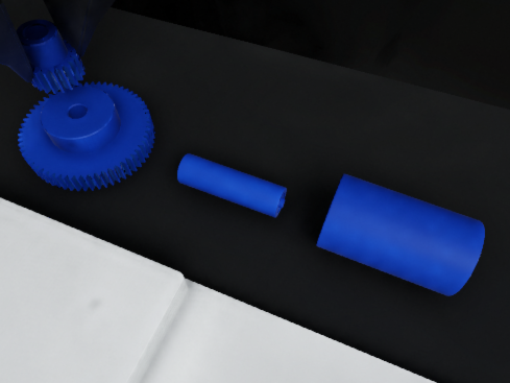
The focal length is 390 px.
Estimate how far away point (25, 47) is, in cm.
14.7
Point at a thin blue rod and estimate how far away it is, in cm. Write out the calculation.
Position in the image: (191, 171)
Edges: (178, 166), (283, 203)
Apparent size = sqrt((283 - 178)**2 + (203 - 166)**2) = 111 px
True size ~ 5.1 cm
Distance = focal length * true size / apparent size = 390 * 5.1 / 111 = 17.9 cm
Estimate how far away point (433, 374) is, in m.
0.15
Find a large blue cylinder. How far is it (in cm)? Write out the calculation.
Position in the image: (367, 214)
Edges: (328, 209), (476, 262)
Apparent size = sqrt((476 - 328)**2 + (262 - 209)**2) = 157 px
True size ~ 5.7 cm
Distance = focal length * true size / apparent size = 390 * 5.7 / 157 = 14.2 cm
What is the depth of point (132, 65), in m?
0.23
